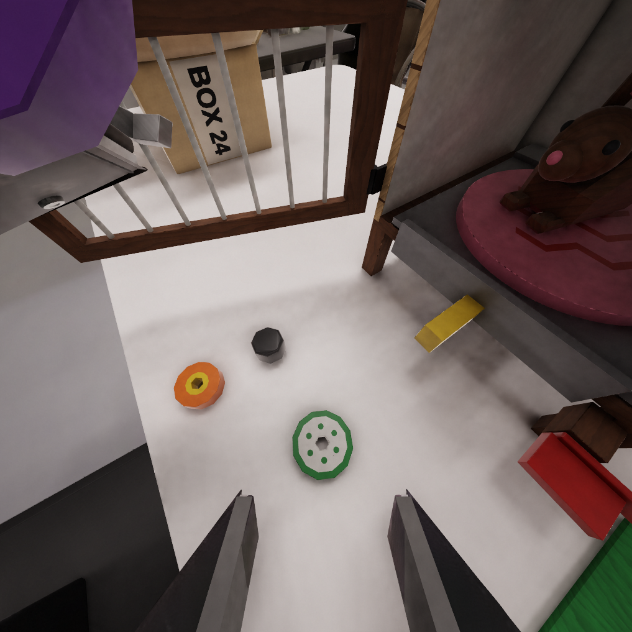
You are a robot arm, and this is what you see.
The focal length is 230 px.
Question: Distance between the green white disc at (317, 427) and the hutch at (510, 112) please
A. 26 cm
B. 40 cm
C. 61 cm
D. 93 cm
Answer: A.

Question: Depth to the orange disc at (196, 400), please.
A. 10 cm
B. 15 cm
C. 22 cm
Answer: B.

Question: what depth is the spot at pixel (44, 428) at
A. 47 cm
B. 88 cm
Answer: B.

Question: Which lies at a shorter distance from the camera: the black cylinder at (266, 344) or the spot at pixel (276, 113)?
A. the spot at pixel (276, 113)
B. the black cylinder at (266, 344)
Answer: B.

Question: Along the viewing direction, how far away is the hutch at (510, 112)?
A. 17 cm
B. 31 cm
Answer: A.

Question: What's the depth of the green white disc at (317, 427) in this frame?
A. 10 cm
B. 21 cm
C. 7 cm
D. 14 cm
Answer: D.

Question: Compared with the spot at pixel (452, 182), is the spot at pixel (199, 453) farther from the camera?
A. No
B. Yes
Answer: A.

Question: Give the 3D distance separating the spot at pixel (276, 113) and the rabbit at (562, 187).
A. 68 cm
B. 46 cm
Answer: B.

